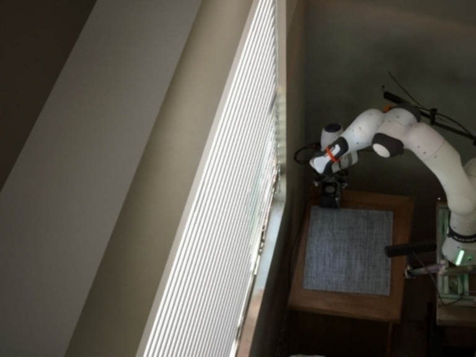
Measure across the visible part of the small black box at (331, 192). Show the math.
Actual size: about 11.0 cm
Endpoints: (330, 208), (332, 182)
Size in the image = sqrt((332 - 330)^2 + (208 - 182)^2) = 26 px
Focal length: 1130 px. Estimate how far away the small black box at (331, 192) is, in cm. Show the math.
Depth = focal length * actual size / size in the image = 1130 * 11.0 / 26 = 478.1 cm
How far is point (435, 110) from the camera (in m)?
4.280
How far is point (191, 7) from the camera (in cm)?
317.5
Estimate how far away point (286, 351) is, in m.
4.880
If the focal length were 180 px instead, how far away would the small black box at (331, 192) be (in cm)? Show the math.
Depth = focal length * actual size / size in the image = 180 * 11.0 / 26 = 76.2 cm
